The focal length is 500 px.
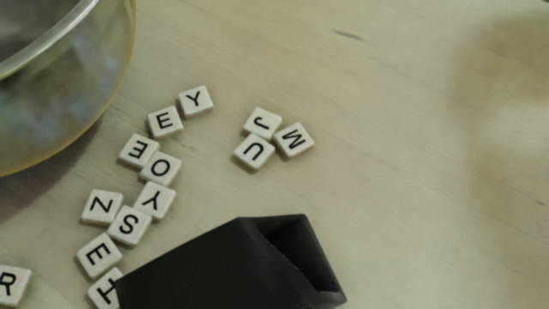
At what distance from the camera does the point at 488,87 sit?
1.071 ft

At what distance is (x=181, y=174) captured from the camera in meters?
0.30

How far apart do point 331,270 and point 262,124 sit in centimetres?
11.5

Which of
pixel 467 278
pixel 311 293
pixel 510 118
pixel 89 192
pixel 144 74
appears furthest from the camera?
pixel 144 74

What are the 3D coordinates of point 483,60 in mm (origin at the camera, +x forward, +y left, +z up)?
(339, -142, 64)

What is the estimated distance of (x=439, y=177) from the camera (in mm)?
293

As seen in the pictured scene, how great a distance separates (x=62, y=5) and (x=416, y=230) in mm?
283

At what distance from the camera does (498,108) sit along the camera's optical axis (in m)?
0.32

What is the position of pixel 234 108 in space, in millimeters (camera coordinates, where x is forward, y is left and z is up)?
(323, 26, 30)

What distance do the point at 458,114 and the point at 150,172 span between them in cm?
19.5

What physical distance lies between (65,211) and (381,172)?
0.610ft

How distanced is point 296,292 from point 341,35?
0.22 m

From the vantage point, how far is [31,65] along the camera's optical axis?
204 millimetres

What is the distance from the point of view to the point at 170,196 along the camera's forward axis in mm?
285

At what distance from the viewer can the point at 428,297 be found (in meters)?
0.26

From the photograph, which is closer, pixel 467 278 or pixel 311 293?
pixel 311 293

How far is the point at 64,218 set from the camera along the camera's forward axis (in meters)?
0.28

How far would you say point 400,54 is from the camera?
344 millimetres

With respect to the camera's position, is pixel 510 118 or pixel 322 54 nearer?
pixel 510 118

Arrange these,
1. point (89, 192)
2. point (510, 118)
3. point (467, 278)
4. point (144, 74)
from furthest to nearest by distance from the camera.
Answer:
point (144, 74) > point (510, 118) > point (89, 192) > point (467, 278)

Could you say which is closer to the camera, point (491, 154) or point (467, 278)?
point (467, 278)

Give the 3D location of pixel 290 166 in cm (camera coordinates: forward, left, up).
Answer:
(29.9, -1.0, -0.7)

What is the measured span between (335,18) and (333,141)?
0.11 m
